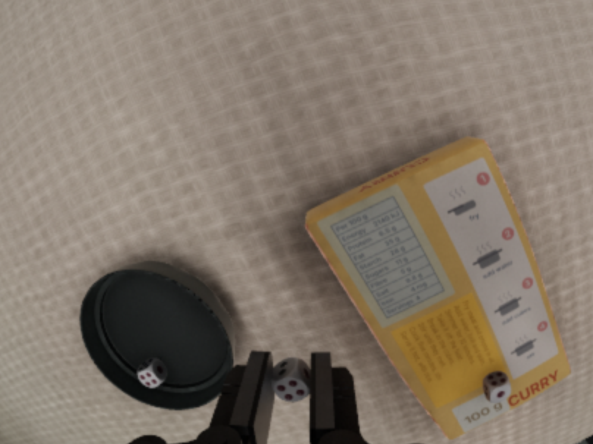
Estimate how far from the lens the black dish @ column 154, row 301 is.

169 mm

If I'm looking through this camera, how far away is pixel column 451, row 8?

129 mm

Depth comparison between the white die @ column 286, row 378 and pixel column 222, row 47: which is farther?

pixel column 222, row 47

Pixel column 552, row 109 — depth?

137 mm

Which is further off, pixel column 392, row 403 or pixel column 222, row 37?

pixel column 392, row 403

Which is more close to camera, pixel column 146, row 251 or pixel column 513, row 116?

pixel column 513, row 116

